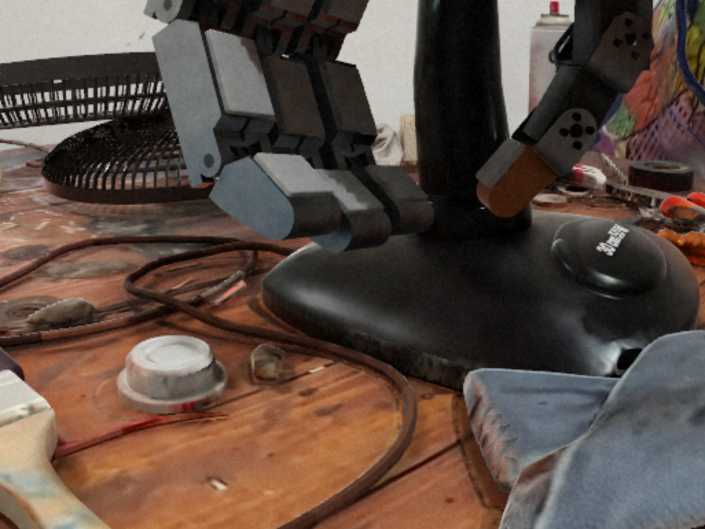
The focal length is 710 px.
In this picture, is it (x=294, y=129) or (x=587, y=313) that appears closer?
(x=294, y=129)

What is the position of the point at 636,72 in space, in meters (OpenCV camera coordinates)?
(0.121, -0.079, 0.275)

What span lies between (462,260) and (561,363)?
0.083 metres

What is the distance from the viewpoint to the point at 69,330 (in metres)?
0.335

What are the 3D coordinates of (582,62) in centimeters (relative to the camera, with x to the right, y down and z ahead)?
(9.8, -8.4, 28.0)

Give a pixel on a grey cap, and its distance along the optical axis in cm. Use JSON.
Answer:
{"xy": [184, 370], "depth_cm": 28.3}

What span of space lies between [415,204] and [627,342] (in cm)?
10.9

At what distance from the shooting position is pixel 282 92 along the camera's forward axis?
27.2 cm

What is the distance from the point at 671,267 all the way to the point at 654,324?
7.5 cm

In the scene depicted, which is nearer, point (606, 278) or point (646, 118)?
point (606, 278)

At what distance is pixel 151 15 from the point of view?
0.817 ft

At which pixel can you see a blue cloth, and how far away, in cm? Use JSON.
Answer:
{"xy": [630, 462], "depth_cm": 18.8}

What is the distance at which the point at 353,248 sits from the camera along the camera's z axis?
26.3 cm

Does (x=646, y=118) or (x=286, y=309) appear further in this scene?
(x=646, y=118)

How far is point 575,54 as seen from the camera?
0.997 feet

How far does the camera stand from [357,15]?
313 millimetres

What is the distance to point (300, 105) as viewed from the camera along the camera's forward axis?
280 millimetres

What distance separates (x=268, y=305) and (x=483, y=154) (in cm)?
13.9

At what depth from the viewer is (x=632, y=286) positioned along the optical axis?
1.039 feet
